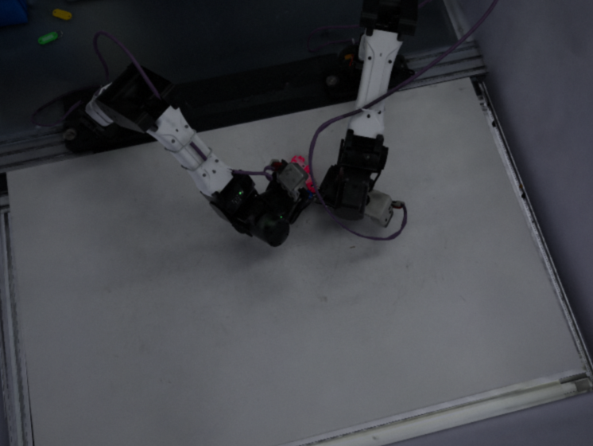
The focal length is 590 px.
| the surface at (450,38) or the surface at (204,411) farther away | The surface at (450,38) |
| the surface at (276,177) depth from viewpoint | 1.19m |
| direct distance the surface at (204,411)–the surface at (136,395) | 0.14m |
